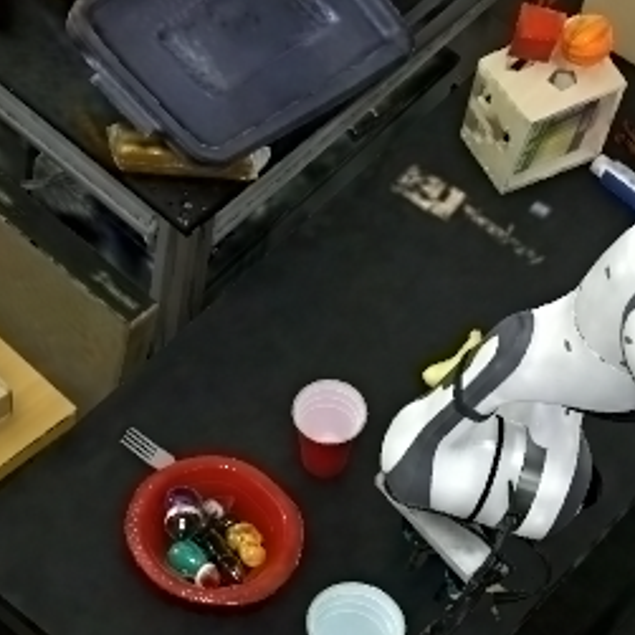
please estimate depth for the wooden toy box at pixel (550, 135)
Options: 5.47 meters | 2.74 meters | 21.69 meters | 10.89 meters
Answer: 2.74 meters
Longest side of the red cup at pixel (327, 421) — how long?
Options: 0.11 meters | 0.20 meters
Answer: 0.11 meters
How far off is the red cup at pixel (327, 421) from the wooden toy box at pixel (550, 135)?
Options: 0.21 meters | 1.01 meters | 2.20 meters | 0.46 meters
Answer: 0.46 meters
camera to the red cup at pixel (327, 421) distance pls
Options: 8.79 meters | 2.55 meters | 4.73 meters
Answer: 2.55 meters
